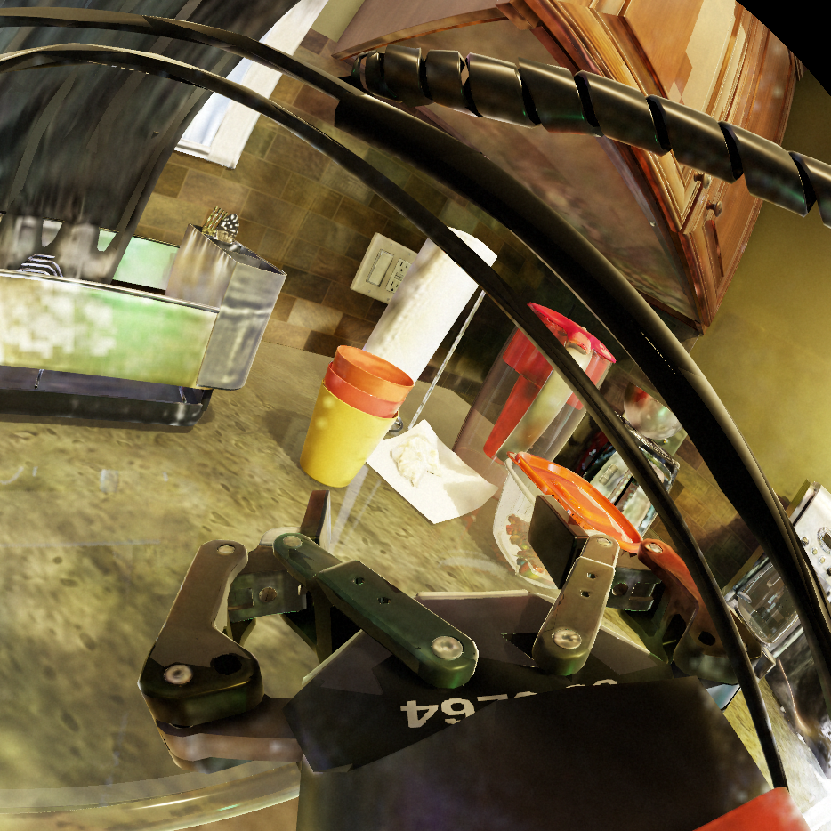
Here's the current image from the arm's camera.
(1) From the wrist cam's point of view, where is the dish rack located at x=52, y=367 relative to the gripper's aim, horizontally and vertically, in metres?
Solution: left 0.254, up 0.060
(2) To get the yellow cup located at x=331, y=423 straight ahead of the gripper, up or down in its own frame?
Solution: down
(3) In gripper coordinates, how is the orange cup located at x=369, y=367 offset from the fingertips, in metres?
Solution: left 0.021, up 0.029, forward 0.255
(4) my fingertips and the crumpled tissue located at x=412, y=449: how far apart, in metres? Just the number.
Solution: 0.336
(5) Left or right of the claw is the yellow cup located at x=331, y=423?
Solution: left
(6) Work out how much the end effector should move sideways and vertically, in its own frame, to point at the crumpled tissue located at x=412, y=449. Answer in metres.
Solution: right 0.032, down 0.078
